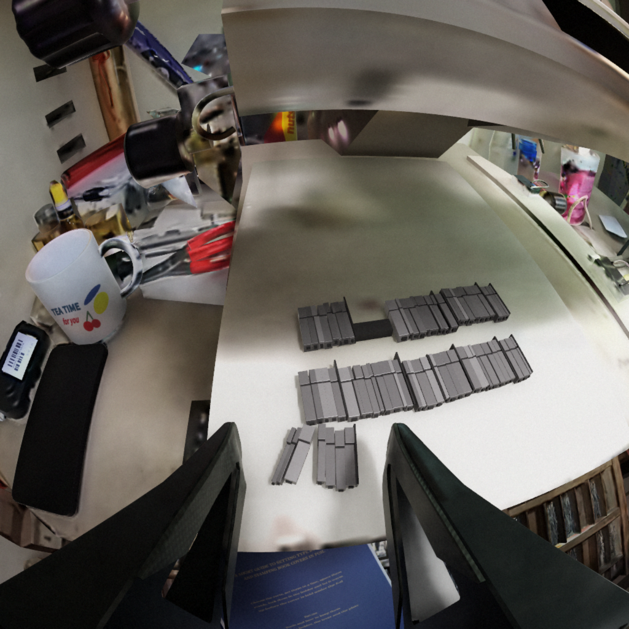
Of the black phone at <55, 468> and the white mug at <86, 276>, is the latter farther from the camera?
Yes.
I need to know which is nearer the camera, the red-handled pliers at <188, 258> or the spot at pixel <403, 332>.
The spot at pixel <403, 332>, I think.
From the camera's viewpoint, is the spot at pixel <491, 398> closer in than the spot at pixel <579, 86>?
No.
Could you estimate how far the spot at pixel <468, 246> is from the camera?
Depth: 7.9 in.
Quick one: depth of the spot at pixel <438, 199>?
The camera is 9.6 in from the spot at pixel <438, 199>.
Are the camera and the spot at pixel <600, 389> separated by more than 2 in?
Yes.
